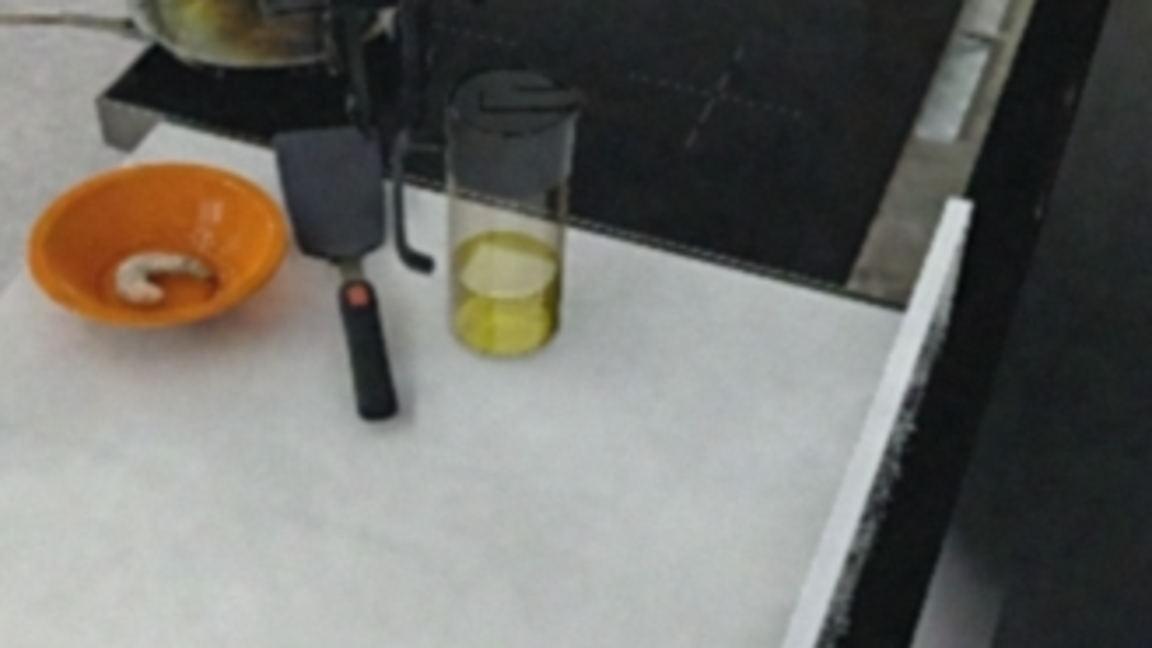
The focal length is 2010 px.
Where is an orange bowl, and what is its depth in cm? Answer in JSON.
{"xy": [152, 201], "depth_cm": 139.8}
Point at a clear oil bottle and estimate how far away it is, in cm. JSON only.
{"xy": [530, 232], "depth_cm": 124.4}
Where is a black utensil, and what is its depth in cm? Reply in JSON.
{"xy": [348, 166], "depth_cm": 143.2}
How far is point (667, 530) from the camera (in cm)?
120.0
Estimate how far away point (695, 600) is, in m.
1.158
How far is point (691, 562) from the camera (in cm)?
118.1
